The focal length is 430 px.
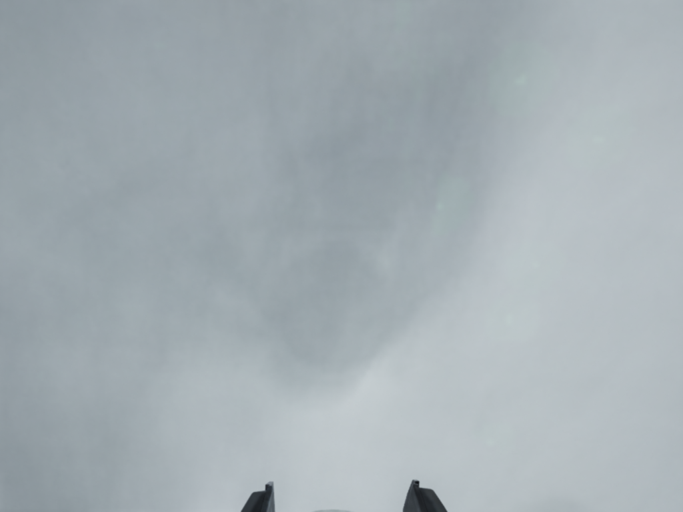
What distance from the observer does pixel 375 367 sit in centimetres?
12.2

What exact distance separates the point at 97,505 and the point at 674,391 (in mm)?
187

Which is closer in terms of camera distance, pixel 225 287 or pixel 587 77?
pixel 587 77

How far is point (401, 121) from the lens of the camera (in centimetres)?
9.6

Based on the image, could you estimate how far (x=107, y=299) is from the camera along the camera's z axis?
0.11m

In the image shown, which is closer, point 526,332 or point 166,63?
point 166,63

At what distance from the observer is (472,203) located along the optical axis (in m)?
0.10

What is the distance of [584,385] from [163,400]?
0.12 metres

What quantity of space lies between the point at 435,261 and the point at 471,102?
3.8 cm

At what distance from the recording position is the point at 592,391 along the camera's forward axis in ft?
0.41

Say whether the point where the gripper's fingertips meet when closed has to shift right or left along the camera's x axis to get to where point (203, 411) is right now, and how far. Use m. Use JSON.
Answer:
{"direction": "left", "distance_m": 0.040}

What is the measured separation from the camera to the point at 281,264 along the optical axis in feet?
0.36

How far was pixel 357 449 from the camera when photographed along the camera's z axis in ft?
0.44

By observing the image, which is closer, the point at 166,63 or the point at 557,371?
the point at 166,63

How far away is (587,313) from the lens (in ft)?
0.38

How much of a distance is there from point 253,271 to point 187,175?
1.12 inches

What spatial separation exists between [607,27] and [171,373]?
0.448 feet

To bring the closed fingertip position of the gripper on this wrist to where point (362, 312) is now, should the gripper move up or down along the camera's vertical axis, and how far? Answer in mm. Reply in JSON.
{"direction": "up", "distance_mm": 37}

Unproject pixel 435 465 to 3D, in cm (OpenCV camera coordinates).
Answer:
(3.0, 6.7, 13.7)

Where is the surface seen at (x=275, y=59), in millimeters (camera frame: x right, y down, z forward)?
(-14, -42, 91)

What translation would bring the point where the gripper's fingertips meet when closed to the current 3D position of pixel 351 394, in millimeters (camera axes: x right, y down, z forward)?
(4, -12, 36)

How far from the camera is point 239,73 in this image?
0.09 meters

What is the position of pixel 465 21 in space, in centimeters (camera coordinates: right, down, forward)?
(2.6, -4.8, 8.8)

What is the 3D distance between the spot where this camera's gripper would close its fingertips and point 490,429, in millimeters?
62

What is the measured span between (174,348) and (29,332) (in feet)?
0.13
